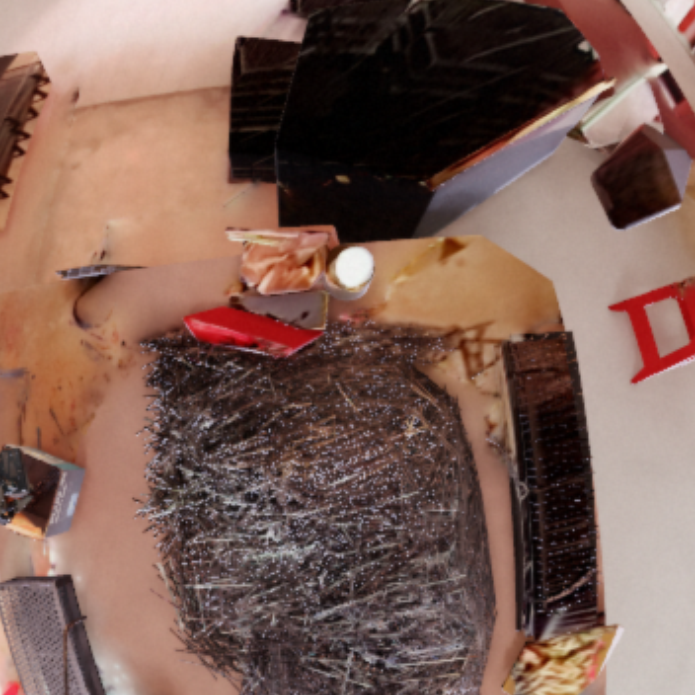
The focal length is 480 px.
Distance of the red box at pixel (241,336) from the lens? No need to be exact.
Somewhere near 83 cm.

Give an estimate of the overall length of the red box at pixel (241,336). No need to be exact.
Best guess, 23 cm.

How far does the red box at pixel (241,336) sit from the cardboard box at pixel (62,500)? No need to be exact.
44 cm or so.

